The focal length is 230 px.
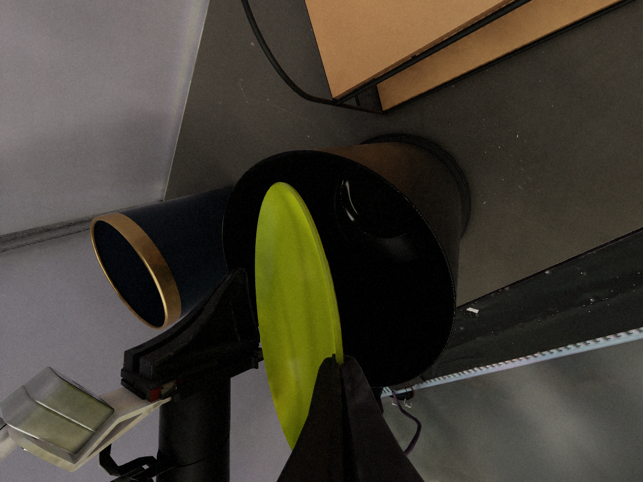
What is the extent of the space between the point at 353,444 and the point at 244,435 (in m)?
0.72

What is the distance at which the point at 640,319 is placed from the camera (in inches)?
11.54

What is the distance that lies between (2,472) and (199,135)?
697 millimetres

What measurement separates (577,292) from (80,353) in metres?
0.90

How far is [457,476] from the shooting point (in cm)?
55.7

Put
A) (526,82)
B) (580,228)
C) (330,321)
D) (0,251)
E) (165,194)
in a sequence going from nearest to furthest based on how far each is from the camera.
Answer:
(330,321) < (526,82) < (580,228) < (0,251) < (165,194)

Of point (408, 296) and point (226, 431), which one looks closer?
point (226, 431)

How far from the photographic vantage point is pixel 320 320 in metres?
0.11

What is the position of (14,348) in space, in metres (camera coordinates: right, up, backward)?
(-0.601, -0.210, -0.458)

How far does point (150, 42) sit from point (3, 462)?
0.77 m

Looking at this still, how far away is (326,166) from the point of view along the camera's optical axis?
0.33 m

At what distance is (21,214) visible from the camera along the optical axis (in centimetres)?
51.8

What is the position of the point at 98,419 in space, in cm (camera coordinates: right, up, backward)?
(-13.3, -10.6, -13.9)

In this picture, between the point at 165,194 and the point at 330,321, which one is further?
the point at 165,194

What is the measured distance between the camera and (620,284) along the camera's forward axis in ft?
0.96

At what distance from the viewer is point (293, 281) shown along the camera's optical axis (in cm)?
14.9

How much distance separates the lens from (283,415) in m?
0.16
